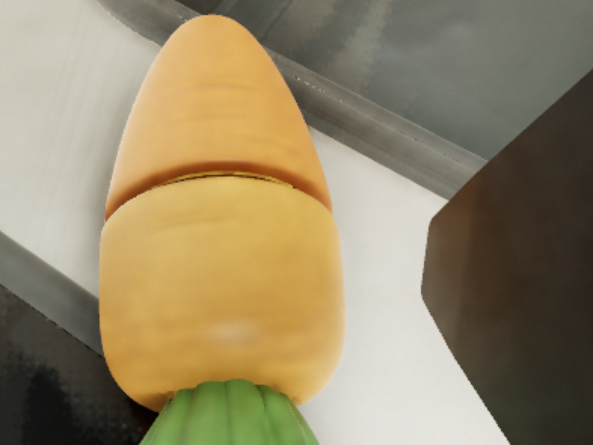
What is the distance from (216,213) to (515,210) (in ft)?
0.131

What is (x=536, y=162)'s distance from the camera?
0.233 feet

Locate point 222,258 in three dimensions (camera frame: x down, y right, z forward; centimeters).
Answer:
(0.5, -1.0, 9.6)

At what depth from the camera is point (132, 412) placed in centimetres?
12.1

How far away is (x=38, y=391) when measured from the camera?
0.397ft

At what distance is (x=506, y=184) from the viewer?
7.7cm

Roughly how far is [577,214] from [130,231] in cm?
5.9

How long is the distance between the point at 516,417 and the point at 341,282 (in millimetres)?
36

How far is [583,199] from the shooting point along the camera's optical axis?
6.4cm

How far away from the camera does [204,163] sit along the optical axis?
0.104 m

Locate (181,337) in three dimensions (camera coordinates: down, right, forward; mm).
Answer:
(14, -15, 94)

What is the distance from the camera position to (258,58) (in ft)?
0.407

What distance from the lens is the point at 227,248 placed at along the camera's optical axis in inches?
3.81

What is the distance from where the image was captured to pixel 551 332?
2.77 inches

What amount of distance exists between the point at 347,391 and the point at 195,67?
0.198 feet

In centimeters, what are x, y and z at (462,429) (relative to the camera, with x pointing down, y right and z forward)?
(3.4, 2.7, 12.9)
